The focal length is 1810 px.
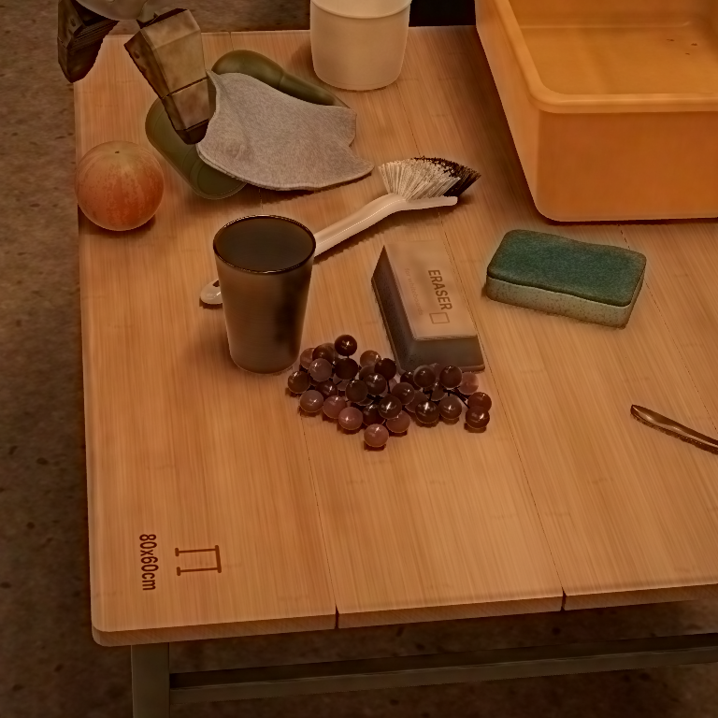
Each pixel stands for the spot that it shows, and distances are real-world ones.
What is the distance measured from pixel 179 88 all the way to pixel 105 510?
0.334m

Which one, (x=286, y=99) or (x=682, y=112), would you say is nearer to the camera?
(x=682, y=112)

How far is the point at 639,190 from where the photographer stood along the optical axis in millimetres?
1481

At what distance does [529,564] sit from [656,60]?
724mm

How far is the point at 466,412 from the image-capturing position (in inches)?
50.42

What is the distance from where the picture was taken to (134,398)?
51.07 inches

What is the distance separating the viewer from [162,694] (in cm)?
122.3

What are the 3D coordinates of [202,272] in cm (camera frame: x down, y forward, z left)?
(-6.8, 142.8, 12.4)

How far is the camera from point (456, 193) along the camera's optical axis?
4.938ft

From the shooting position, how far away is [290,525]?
47.07 inches

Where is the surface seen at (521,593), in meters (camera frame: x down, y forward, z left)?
(0.149, 1.153, -0.103)

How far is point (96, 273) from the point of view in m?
1.422

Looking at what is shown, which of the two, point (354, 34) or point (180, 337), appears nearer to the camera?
point (180, 337)

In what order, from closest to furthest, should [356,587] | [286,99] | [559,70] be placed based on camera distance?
[356,587] → [286,99] → [559,70]

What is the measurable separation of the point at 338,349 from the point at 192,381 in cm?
10.9

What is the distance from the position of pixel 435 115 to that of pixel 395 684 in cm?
59.4

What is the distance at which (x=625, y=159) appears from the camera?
4.782 feet
